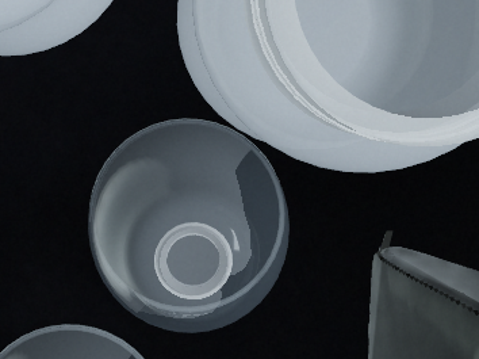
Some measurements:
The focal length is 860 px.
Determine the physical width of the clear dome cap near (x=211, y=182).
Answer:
40 millimeters
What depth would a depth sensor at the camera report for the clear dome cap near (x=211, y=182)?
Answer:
158 millimeters
